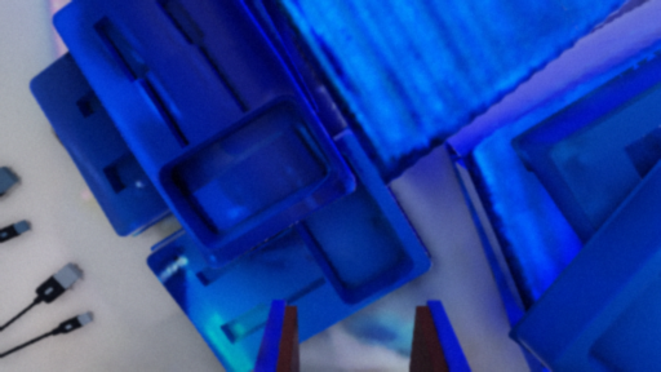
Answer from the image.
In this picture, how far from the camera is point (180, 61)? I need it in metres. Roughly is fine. 0.20 metres
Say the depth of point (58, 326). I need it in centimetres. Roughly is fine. 27 centimetres
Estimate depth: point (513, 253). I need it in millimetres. 167 millimetres
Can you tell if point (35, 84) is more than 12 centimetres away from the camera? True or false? true
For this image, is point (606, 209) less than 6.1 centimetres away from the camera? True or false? false
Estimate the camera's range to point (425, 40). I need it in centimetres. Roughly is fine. 15 centimetres
